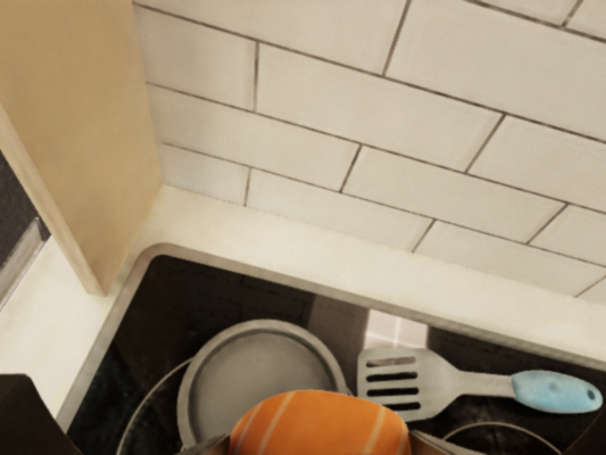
The straight-line distance between the spatula near (537, 388) and the point at (18, 344) is 23.9 cm.
From the look of it, the spatula near (537, 388) is 22.0 cm from the camera.
When the point at (169, 172) and the point at (125, 331) are compared by distance to the camera, the closer is the point at (125, 331).
From the camera's viewpoint, the farther of the point at (251, 323) and the point at (8, 19) is the point at (251, 323).
The point at (18, 344) lies at roughly 21.8 cm from the camera.
